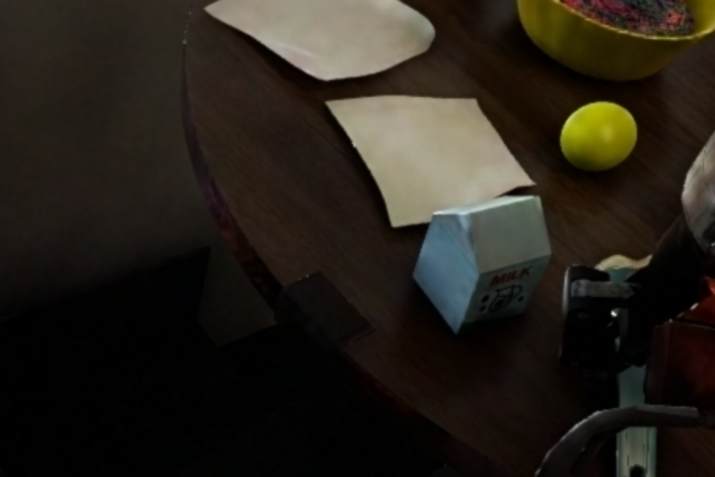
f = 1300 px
How wide is the yellow lemon at pixel (582, 146) from the gripper's point of view? Measure in cm. Digits only. Answer: 5.2
Guess how far the small teal measuring cup at pixel (639, 446) is from the lens. Measure in cm. Digits only. Answer: 71.0
Out of the paper napkin at pixel (421, 174) and the multicoloured pellets at pixel (678, 14), which is closer in? Answer: paper napkin
